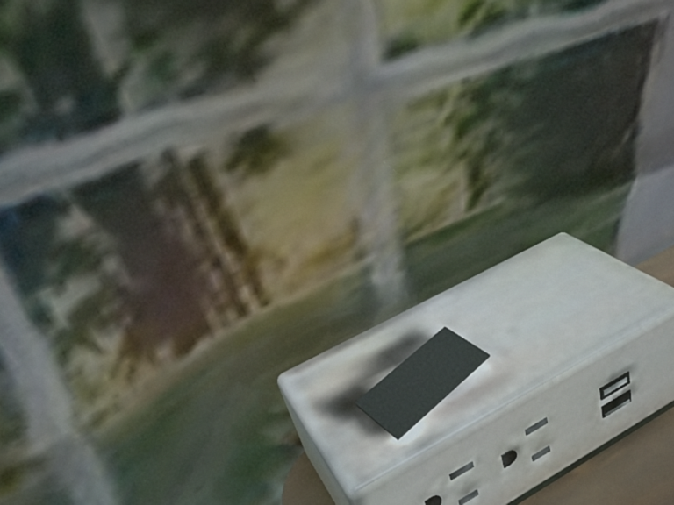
[INFO] 3D dist the surface at (x=332, y=238) to the white small box at (x=448, y=428): 8.5 cm
[INFO] 3D dist the surface at (x=333, y=452) to the surface at (x=25, y=21): 15.2 cm
[INFO] 3D dist the surface at (x=666, y=388) to the surface at (x=38, y=420): 21.7 cm
